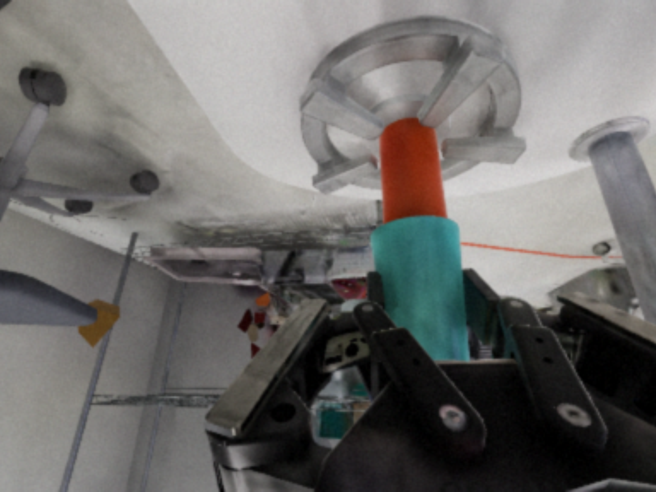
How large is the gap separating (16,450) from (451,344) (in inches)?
73.08

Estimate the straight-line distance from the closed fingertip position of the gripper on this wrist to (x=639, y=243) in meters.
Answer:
0.136

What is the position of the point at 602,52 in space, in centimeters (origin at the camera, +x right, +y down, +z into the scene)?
(13.9, -9.7, 14.7)

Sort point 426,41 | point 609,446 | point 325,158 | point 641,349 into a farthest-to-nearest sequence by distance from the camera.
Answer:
1. point 325,158
2. point 426,41
3. point 641,349
4. point 609,446

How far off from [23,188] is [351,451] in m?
1.154

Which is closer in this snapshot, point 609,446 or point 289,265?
point 609,446

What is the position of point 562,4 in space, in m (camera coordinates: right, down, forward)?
(0.103, -0.105, 0.129)

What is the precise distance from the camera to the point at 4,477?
1.250m

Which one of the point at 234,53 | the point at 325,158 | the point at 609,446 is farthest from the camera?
the point at 325,158

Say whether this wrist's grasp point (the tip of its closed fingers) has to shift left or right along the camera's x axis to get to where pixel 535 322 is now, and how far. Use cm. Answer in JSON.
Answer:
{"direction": "right", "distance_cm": 2.2}

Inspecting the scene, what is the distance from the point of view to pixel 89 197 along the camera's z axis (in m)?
0.955

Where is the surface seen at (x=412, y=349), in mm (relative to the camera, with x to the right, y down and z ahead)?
(25, 30, 87)

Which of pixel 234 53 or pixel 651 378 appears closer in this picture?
pixel 651 378

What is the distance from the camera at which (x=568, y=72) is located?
0.521ft

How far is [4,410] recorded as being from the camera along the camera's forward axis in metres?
1.264

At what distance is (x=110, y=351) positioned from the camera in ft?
5.569

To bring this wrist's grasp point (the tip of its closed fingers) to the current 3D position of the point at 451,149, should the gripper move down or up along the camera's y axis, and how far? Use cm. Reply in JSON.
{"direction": "up", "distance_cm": 8.0}

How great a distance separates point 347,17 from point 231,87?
7.6 cm

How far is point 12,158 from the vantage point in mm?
778

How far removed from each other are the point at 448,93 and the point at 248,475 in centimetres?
16.3

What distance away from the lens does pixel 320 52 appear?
6.18 inches

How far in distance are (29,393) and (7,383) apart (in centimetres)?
10.0

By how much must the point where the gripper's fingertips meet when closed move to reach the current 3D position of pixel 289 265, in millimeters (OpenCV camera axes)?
(-201, 62, 1159)

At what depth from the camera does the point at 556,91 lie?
0.170 m

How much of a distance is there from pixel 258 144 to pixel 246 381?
0.181 metres

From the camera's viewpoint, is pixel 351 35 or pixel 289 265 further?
pixel 289 265

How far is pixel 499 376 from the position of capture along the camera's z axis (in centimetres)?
8.3
